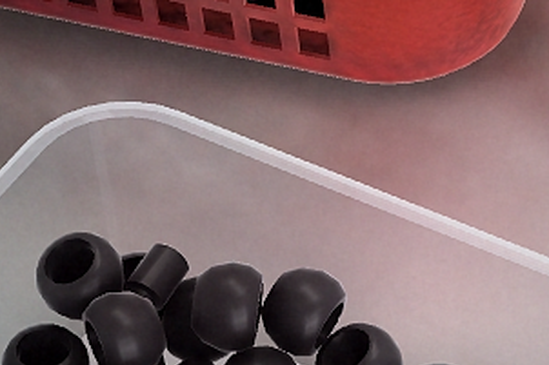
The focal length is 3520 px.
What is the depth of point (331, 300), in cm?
69.2
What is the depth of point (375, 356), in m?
0.692
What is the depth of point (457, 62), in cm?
77.0
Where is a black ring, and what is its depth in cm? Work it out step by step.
Position in the image: (71, 280)
Endpoints: (43, 299), (112, 247)
Span in the image = √((112 − 43)² + (299 − 247)²) = 86 px
True span ≈ 1.7 cm
Distance = focal length × true span / span in the image = 3520 × 1.7 / 86 = 69.6 cm
